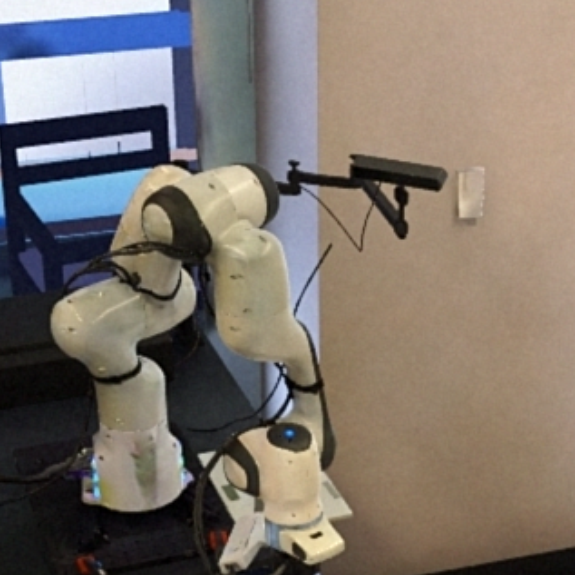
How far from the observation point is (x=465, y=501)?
13.182 ft

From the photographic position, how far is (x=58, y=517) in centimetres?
284.6

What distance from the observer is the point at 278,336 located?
2427mm

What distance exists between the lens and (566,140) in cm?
372.3

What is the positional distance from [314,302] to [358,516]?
559mm

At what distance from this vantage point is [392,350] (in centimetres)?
380.5

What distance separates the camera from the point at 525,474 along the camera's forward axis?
13.241 feet

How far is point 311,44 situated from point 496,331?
32.25 inches

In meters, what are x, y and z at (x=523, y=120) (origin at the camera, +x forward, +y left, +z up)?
(3.675, -0.519, 0.368)

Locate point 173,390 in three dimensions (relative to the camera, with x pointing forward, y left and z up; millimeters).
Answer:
(3300, 223, -203)

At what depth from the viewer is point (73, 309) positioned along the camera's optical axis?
2.608 metres

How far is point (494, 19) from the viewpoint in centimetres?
356.6

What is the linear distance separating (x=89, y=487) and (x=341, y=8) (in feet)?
3.921

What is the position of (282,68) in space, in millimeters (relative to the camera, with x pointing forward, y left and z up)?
(3780, 11, 493)

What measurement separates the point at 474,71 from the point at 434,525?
1120mm

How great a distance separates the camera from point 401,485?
395.0 centimetres

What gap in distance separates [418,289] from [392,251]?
117mm
